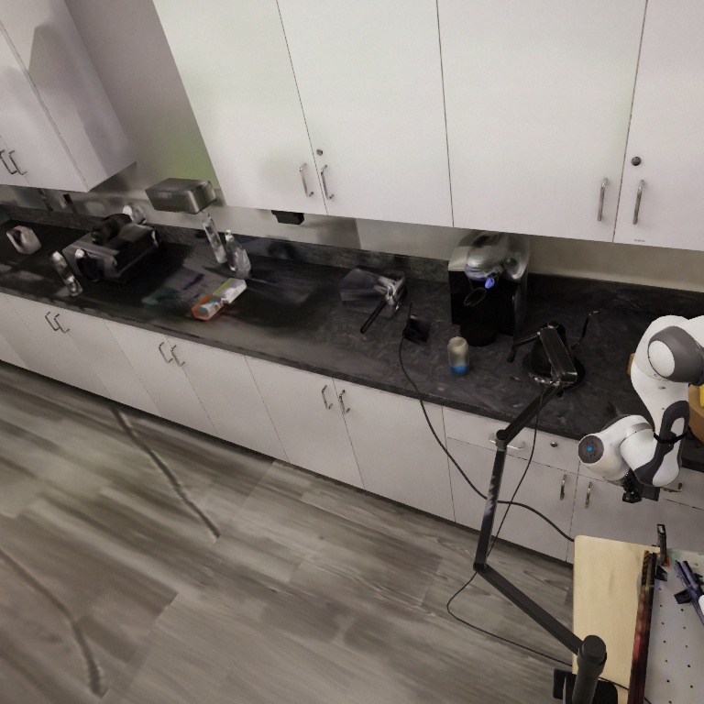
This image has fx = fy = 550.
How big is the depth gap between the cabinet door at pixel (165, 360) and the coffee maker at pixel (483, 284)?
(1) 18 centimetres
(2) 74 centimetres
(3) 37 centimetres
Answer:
2
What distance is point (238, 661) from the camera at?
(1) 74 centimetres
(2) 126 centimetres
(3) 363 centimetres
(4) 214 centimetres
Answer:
4
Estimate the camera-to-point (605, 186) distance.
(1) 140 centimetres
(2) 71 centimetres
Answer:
1
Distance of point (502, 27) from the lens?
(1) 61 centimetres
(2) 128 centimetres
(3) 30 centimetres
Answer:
2
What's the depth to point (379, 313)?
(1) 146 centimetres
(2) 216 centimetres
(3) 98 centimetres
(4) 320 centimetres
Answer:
2
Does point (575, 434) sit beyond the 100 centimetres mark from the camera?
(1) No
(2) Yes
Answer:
2
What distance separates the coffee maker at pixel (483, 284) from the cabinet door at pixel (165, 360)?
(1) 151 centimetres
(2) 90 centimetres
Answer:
1
